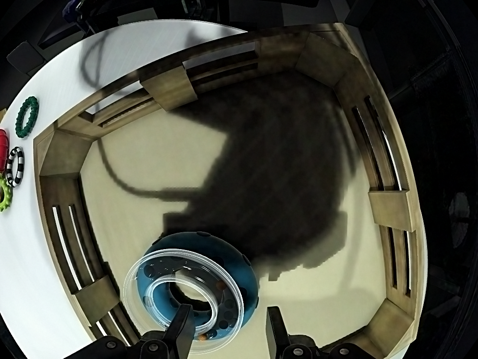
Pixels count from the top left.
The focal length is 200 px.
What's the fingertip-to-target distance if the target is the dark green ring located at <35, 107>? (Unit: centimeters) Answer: 33.6 centimeters, roughly.
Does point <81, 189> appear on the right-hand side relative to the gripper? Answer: No
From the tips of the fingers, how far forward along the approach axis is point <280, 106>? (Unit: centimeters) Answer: Around 4.9 centimeters to go.
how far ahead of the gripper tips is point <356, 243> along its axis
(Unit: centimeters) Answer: Estimated 4.6 centimeters.
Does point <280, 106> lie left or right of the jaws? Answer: That's right.
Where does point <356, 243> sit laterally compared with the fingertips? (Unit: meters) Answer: Looks like 0.110 meters right.
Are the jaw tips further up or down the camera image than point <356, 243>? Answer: The jaw tips are further down in the camera image.
